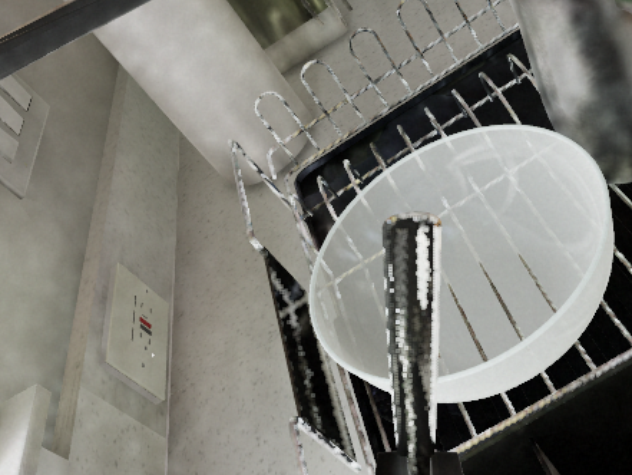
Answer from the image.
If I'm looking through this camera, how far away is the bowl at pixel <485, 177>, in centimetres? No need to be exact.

48 centimetres or so.

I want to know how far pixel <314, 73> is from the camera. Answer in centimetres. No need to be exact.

It's roughly 96 centimetres from the lens.

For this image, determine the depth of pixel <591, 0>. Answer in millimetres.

Maybe 369 millimetres.

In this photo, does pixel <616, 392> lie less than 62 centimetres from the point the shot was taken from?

Yes.

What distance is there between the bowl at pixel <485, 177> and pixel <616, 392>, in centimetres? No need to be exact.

roughly 22 centimetres

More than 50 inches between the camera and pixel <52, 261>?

No.

